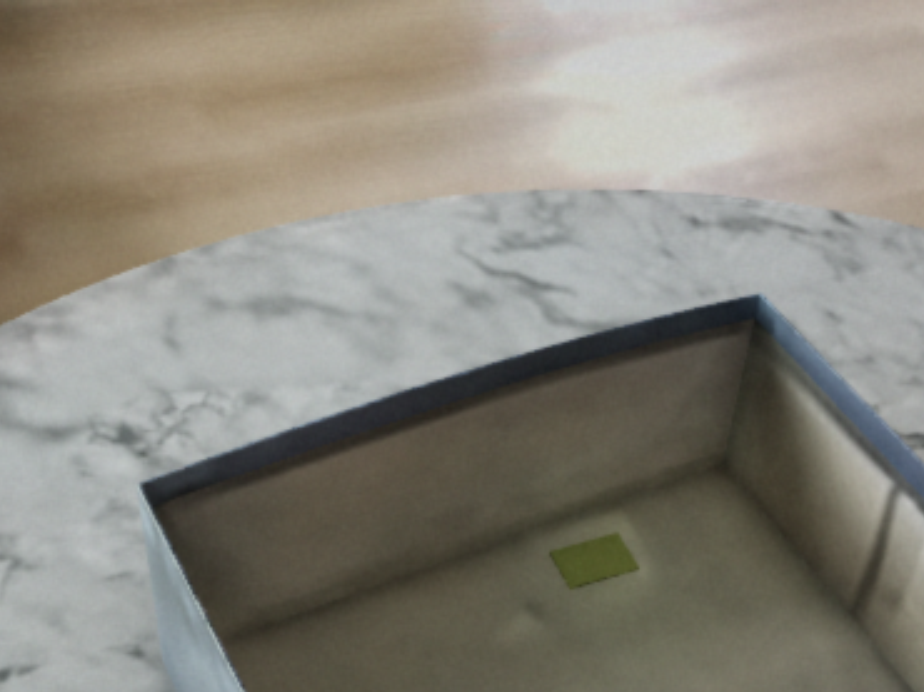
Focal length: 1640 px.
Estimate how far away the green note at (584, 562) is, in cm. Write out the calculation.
Real span ≈ 3.7 cm
Endpoints: (559, 570), (629, 550)
Span in the image = sqrt((629 - 559)^2 + (570 - 550)^2) = 73 px
Depth = focal length * real span / span in the image = 1640 * 3.7 / 73 = 83.1 cm
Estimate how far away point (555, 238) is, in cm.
100.0
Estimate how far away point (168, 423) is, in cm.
84.7
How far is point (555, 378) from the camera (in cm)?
76.0
